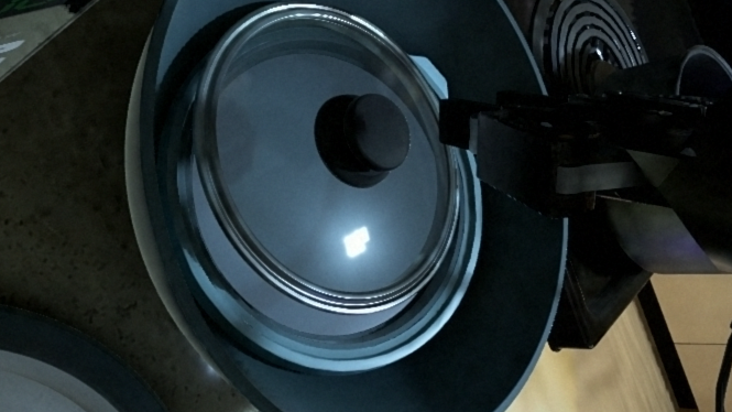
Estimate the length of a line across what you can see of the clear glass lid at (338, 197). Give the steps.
Actual size: about 18.7 cm
Opposite edges: (271, 4), (378, 311)
Apparent size = sqrt((378 - 271)^2 + (311 - 4)^2) = 325 px
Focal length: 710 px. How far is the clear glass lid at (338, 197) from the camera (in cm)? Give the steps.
Distance from the camera = focal length * actual size / apparent size = 710 * 18.7 / 325 = 40.9 cm
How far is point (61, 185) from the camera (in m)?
0.376
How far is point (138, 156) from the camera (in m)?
0.286
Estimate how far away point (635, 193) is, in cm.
24.3
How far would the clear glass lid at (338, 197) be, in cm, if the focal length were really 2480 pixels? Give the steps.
Distance from the camera = focal length * actual size / apparent size = 2480 * 18.7 / 325 = 142.7 cm
